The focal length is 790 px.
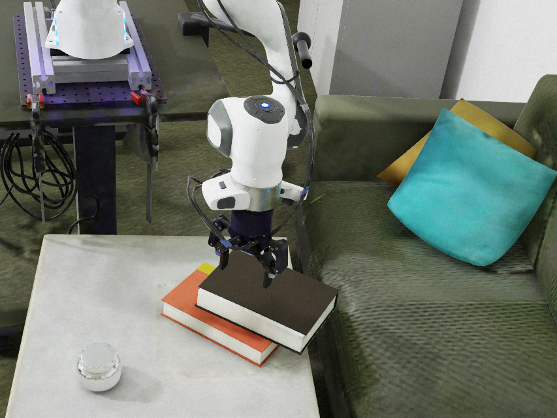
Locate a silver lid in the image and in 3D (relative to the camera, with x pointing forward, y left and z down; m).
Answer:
[93, 356], at (1.431, 0.333, 0.267)

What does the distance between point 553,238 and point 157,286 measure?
90.9cm

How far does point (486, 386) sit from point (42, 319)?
909mm

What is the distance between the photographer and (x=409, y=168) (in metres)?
2.077

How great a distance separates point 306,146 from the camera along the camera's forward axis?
3.079 meters

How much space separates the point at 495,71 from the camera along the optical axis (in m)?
2.814

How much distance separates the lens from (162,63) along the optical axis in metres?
1.892

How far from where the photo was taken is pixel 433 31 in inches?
117.81

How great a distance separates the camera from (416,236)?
1.939 metres

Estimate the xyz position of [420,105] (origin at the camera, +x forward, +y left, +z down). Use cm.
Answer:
(215.1, -38.6, -28.2)

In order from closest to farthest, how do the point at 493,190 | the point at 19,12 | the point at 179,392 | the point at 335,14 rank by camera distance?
1. the point at 179,392
2. the point at 493,190
3. the point at 19,12
4. the point at 335,14

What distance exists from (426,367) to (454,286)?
0.810 ft

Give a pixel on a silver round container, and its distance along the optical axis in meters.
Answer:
[94, 385], 1.426 meters

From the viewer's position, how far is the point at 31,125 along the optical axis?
1630 millimetres

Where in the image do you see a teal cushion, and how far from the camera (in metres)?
[485, 215], 1.834 metres

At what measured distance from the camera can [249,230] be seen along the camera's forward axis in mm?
1360

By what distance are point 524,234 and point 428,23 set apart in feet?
4.176

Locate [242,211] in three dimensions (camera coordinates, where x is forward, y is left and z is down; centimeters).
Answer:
(134.7, 6.1, 0.5)

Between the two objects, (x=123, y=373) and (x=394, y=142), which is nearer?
(x=123, y=373)

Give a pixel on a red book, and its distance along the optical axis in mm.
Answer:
(249, 343), 1521 mm

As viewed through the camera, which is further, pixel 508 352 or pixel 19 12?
pixel 19 12
